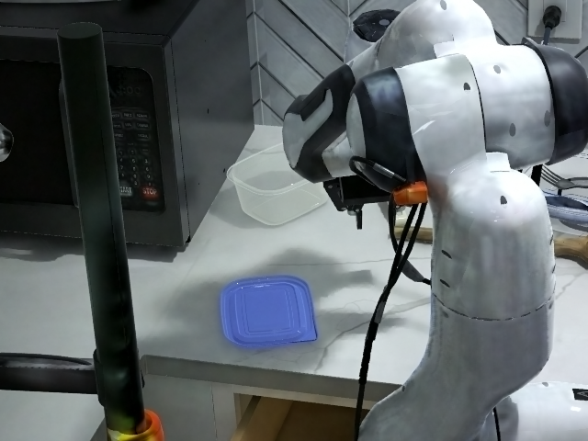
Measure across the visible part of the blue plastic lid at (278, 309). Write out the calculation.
Actual size ≈ 12.1 cm
Endpoints: (220, 317), (313, 305)
Apparent size = √((313 - 220)² + (317 - 305)²) = 94 px
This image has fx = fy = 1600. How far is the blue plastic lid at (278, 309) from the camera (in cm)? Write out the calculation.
Depth = focal length · actual size / apparent size = 1600 · 12.1 / 94 = 206.0 cm
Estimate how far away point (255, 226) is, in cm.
227.9
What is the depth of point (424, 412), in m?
1.461
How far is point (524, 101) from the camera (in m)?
1.370
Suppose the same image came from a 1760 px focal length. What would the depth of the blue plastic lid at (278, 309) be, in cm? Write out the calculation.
Depth = focal length · actual size / apparent size = 1760 · 12.1 / 94 = 226.6 cm
